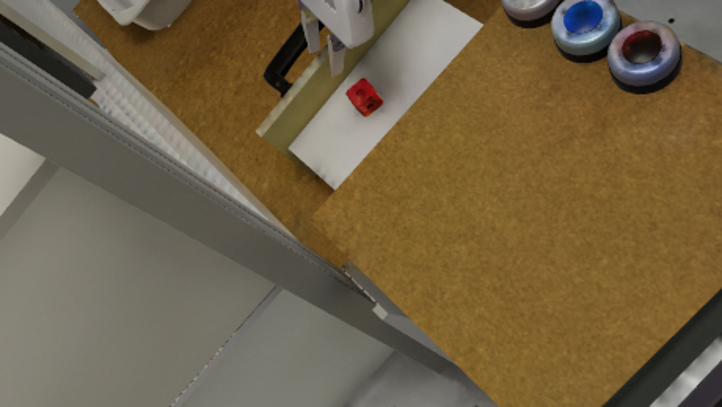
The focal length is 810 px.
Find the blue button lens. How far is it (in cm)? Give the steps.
Pixel: (579, 18)
Endpoints: (569, 31), (597, 3)
Span in pixels = sqrt((597 - 569)**2 + (31 - 3)**2) = 40 px
Real span ~ 4.1 cm
Depth = focal length * real span / span in pixels = 810 * 4.1 / 40 = 83.0 cm
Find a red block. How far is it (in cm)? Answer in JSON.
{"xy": [366, 98], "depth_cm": 113.3}
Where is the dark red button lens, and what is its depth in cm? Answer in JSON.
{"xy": [645, 44], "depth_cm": 83.4}
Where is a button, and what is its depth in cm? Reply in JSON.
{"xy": [565, 43], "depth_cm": 88.4}
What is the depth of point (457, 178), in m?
0.936
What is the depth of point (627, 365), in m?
0.784
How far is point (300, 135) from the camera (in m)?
1.219
